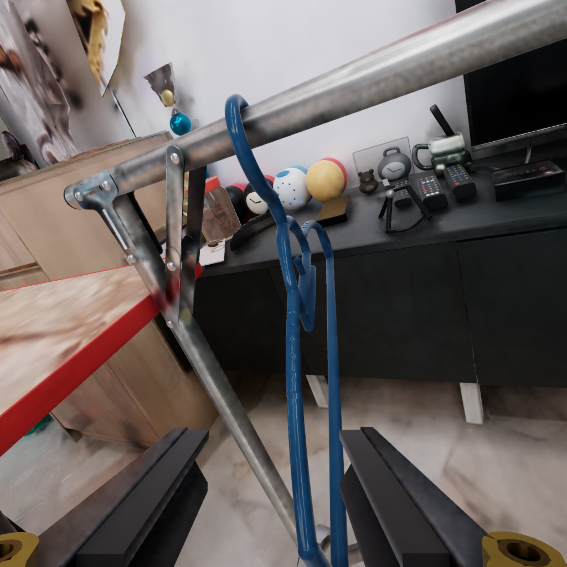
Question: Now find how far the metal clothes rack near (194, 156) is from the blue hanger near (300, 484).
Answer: 7.5 inches

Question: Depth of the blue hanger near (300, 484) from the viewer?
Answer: 5.5 inches

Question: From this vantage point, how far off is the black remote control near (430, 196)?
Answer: 27.8 inches

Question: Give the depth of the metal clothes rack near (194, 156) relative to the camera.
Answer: 8.9 inches

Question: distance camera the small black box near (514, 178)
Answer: 25.1 inches

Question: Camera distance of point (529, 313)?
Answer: 24.6 inches

